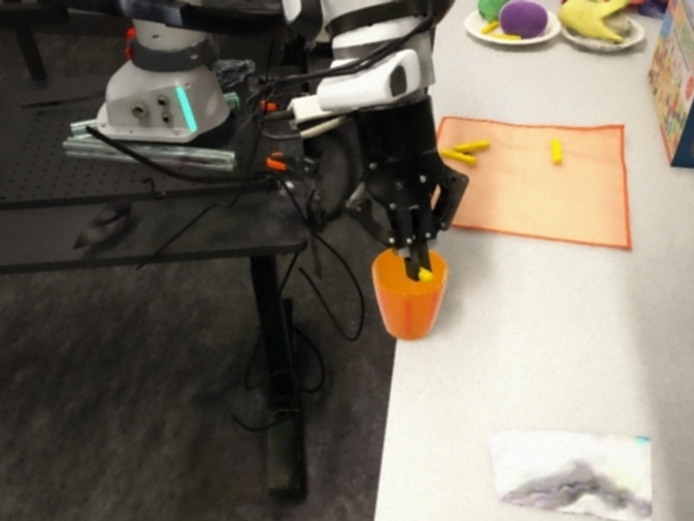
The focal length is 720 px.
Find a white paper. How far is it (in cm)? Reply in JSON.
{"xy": [585, 488], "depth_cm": 64.6}
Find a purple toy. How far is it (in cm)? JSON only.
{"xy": [513, 21], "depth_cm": 128.1}
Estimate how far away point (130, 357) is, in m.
1.931
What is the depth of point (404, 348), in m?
0.770
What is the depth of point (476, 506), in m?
0.636
